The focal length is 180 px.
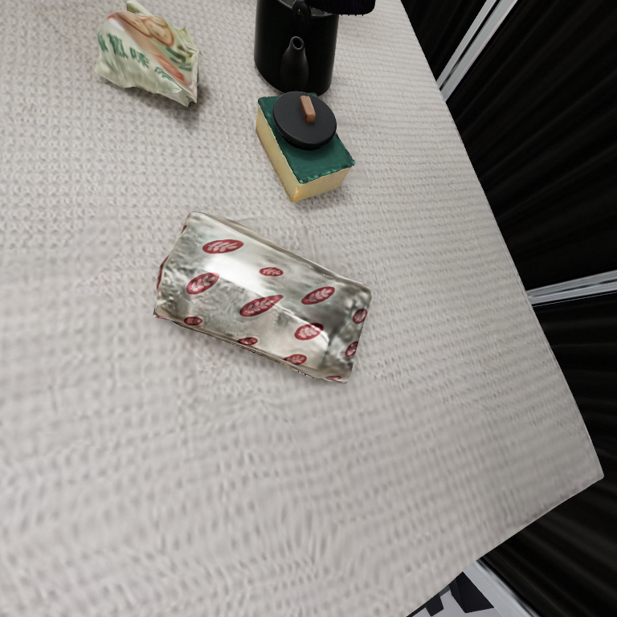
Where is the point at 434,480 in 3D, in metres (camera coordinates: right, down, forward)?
(0.108, 0.148, 0.157)

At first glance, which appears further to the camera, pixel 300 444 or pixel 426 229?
pixel 426 229

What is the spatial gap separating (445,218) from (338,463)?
28.7 cm

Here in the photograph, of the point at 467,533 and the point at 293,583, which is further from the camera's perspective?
the point at 467,533

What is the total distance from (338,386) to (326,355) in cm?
4.8

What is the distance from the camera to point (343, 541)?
135 mm

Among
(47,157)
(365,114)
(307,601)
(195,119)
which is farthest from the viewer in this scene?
(365,114)

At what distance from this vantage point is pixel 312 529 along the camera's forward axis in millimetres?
132

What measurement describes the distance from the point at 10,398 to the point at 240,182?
226 millimetres

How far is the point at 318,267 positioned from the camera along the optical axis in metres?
0.14

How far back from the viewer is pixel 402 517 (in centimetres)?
14.6

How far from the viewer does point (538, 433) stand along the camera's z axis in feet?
0.61

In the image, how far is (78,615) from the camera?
102mm

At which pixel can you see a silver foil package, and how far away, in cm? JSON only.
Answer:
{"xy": [202, 283], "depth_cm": 11.4}

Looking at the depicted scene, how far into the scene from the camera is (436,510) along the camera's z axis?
0.500 feet

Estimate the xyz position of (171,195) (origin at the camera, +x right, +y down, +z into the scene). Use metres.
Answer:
(-0.122, -0.101, 0.163)

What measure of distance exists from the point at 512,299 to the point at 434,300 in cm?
10.6

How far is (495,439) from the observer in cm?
17.6

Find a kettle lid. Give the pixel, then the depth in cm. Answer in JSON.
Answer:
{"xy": [308, 112], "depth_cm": 15.8}
